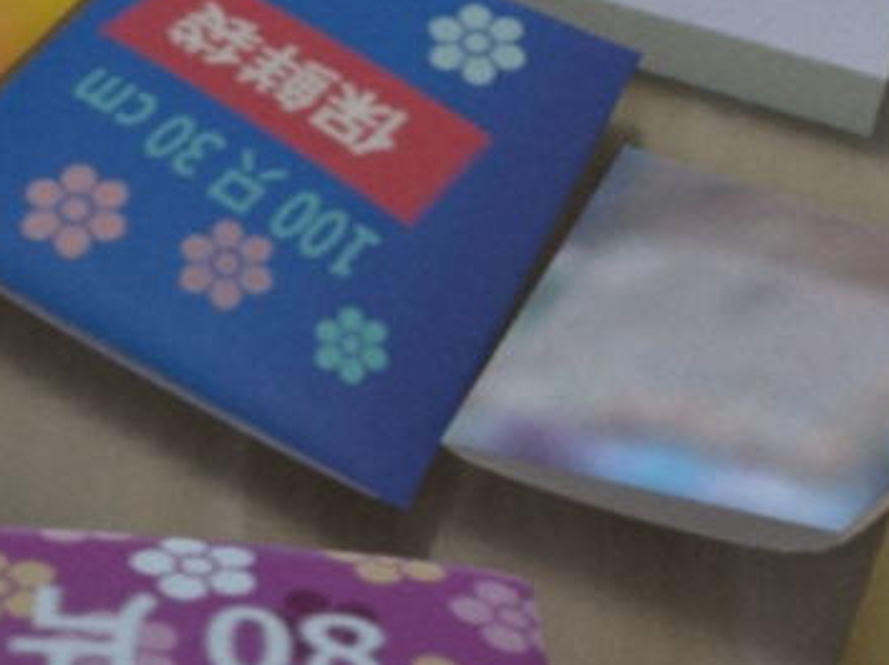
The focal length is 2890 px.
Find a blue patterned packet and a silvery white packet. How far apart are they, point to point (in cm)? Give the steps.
Blue patterned packet: pixel (346, 288), depth ≈ 83.5 cm
Silvery white packet: pixel (721, 338), depth ≈ 83.9 cm
Offset in the image plane ≈ 11.0 cm
Depth offset = 83.9 - 83.5 = 0.4 cm
Total distance = sqrt(offset in the image plane^2 + depth offset^2) = sqrt(11.0^2 + 0.4^2) = 11.0 cm
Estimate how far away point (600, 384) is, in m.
0.82
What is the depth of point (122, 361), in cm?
82.3
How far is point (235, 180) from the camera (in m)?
0.86
